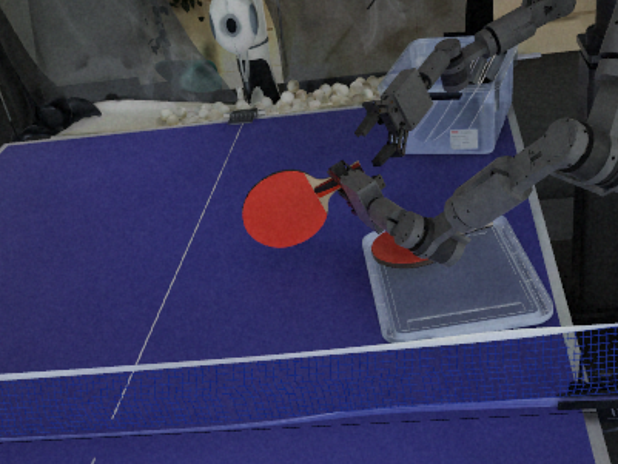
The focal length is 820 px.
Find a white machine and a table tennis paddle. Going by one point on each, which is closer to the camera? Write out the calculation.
White machine: pixel (236, 26), depth ≈ 233.4 cm
Table tennis paddle: pixel (273, 201), depth ≈ 161.2 cm
Depths: 161.2 < 233.4
Closer to the camera: table tennis paddle
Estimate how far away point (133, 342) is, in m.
1.520
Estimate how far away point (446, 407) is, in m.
1.239
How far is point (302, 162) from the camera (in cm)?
209.1
